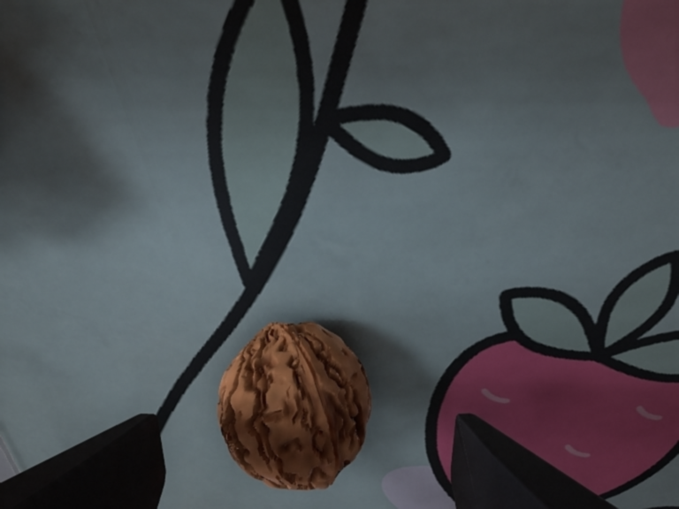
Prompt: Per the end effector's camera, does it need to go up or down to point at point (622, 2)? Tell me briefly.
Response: Shift up, then it points at point (622, 2).

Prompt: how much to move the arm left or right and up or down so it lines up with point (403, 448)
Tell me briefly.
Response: Shift 22 millimeters to the right and 28 millimeters down.

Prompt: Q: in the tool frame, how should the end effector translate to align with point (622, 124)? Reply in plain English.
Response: 55 millimeters to the right and 53 millimeters up in the end effector's frame.

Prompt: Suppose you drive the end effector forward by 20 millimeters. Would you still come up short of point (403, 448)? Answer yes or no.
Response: Yes.

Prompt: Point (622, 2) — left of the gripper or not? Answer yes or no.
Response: No.

